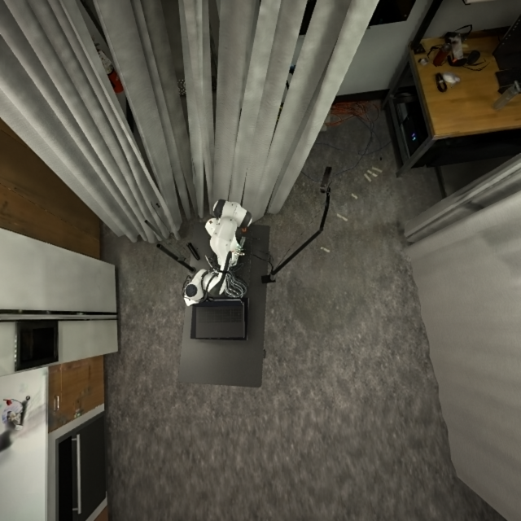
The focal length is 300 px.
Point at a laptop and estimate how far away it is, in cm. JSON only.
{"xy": [223, 313], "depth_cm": 210.8}
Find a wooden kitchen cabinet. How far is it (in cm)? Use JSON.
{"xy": [52, 383], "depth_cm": 220.1}
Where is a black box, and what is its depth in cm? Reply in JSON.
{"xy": [247, 306], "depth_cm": 215.4}
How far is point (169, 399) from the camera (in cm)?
291.8
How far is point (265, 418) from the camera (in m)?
2.866
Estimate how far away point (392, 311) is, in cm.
300.0
